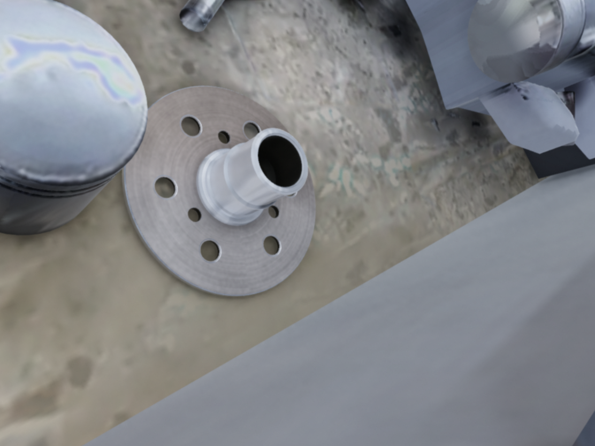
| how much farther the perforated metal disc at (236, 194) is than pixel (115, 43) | 0.062 metres. |
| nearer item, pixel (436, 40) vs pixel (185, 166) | Pixel (185, 166). |
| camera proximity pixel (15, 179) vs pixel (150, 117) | Pixel (15, 179). |
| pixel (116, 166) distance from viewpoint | 0.156 metres. |
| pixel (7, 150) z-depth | 0.137 metres. |
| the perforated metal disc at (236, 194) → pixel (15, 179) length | 0.100 metres. |
